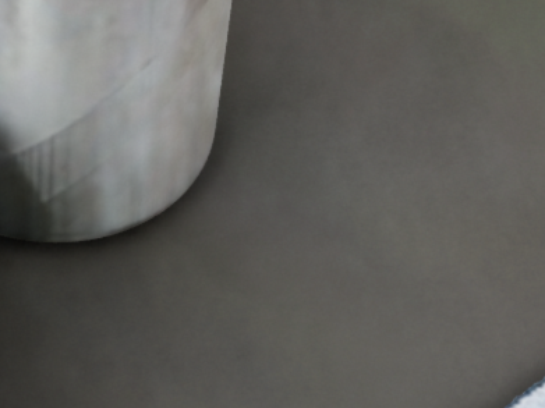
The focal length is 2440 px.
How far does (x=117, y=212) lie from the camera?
2.975 ft

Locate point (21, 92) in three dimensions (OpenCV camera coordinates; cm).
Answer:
(-8.7, -3.8, 84.3)

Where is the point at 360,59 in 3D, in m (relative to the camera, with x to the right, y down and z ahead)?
(0.036, -0.059, 0.986)

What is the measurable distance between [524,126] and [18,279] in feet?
0.70

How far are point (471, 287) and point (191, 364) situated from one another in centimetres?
11.3

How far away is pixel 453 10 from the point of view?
1007mm

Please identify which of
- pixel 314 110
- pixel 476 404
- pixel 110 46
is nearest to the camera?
pixel 110 46

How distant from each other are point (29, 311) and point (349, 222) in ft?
0.42

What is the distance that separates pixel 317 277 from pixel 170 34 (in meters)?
0.13

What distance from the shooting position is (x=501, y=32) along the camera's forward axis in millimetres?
1002

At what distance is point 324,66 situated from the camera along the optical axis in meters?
0.98

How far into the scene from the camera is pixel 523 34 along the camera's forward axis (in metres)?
1.00

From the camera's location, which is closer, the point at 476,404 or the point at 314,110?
the point at 476,404

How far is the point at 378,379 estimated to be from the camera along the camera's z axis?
0.89m

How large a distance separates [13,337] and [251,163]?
0.12 m

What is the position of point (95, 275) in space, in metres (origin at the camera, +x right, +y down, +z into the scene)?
(-0.066, 0.026, 0.909)

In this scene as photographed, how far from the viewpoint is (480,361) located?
2.959 feet

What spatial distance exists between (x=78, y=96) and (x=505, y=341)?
0.619 ft

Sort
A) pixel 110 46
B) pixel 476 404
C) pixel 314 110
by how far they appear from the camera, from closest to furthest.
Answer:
1. pixel 110 46
2. pixel 476 404
3. pixel 314 110

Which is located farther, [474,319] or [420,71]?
[420,71]

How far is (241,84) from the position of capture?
972mm

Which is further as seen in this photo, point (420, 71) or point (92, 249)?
point (420, 71)

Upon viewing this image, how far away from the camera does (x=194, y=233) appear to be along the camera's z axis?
3.035 ft
